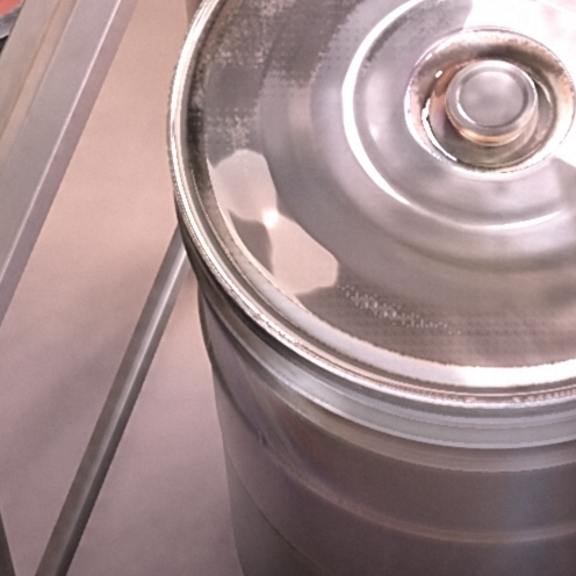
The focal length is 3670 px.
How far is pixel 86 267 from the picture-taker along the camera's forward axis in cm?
348.2

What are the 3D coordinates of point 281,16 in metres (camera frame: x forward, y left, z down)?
(2.681, 0.005, -0.198)

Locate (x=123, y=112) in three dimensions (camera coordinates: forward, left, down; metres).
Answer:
(3.564, 0.160, -0.171)

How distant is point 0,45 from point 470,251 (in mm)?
535

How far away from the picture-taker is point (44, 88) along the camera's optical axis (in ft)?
8.648

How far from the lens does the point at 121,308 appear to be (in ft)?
11.349

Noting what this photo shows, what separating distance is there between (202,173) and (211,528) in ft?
2.538

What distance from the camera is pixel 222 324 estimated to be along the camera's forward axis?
2703 millimetres

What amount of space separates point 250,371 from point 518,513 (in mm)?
225

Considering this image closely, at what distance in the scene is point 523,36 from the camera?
8.717 feet

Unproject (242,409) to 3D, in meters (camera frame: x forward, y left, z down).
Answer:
(2.805, 0.035, 0.093)

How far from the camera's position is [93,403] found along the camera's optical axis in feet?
11.192

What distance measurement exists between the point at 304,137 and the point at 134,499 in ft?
2.662

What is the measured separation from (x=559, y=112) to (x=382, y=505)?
331 millimetres

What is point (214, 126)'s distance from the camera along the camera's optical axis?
8.683 feet

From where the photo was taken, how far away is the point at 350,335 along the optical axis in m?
2.562

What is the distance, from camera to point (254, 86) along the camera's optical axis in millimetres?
2653

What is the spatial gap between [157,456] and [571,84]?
86.8cm
